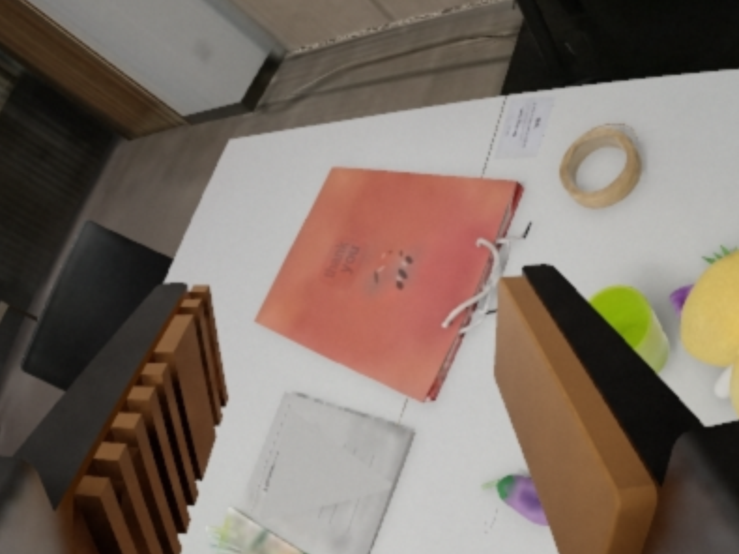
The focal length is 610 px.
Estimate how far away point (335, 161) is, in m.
1.08
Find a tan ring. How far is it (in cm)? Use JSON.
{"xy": [579, 150], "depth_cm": 71.3}
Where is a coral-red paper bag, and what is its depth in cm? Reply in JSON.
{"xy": [406, 234], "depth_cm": 84.4}
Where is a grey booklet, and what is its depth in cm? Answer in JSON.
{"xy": [341, 478], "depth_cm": 71.4}
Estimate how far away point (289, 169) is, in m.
1.17
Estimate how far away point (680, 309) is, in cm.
51.6
